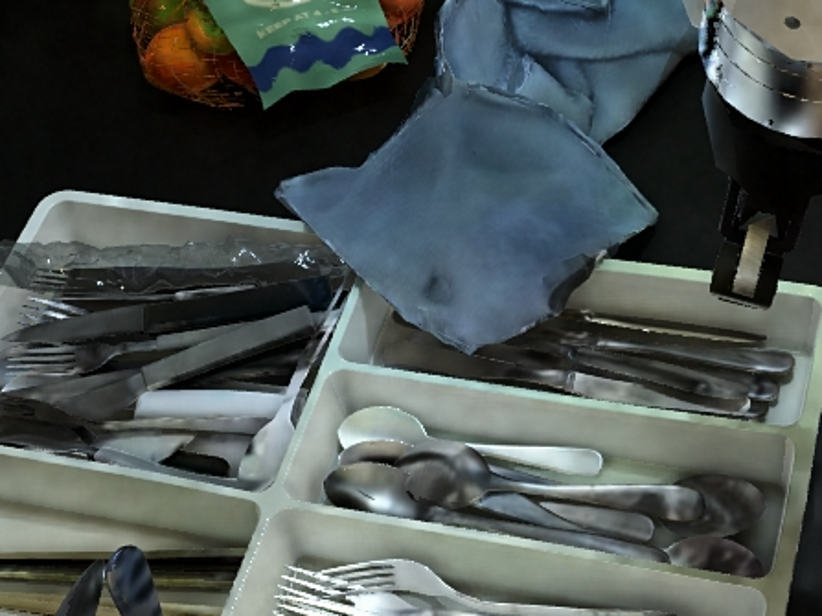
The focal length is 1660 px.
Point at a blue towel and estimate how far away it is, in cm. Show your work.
Pixel: (521, 228)
Opposite edges: (436, 33), (646, 225)
Apparent size = √((646 - 436)² + (225 - 33)²) = 285 px
True size ≈ 17.6 cm
Distance = focal length × true size / apparent size = 1660 × 17.6 / 285 = 102.5 cm
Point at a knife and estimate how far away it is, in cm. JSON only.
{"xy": [697, 353], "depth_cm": 95.6}
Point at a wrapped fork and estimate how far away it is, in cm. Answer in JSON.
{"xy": [19, 267], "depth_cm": 101.2}
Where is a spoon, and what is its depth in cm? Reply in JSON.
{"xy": [442, 479], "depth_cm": 91.2}
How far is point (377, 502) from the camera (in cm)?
92.3
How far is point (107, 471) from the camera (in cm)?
91.3
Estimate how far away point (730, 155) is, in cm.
67.0
